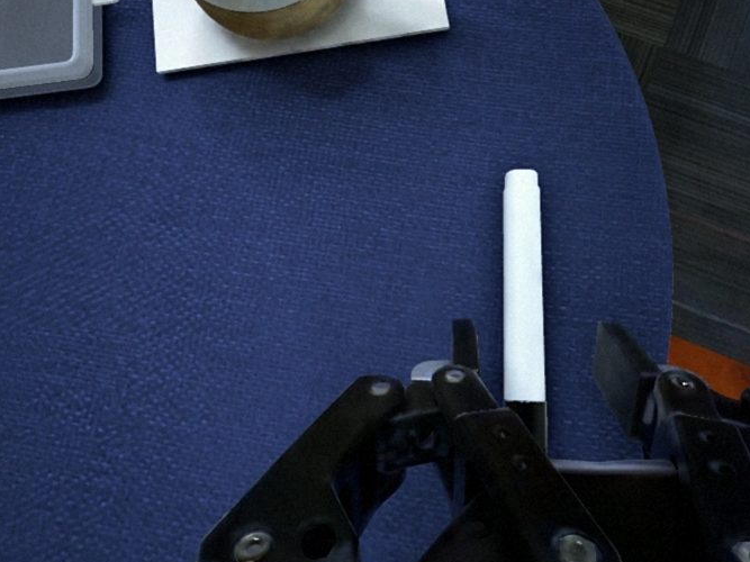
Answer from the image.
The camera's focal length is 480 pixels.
* **the white marker located at (515, 364) width:** 1.7 centimetres.
* **the white marker located at (515, 364) observed depth:** 20.5 centimetres.
* **longest extent of the white marker located at (515, 364):** 10.5 centimetres.
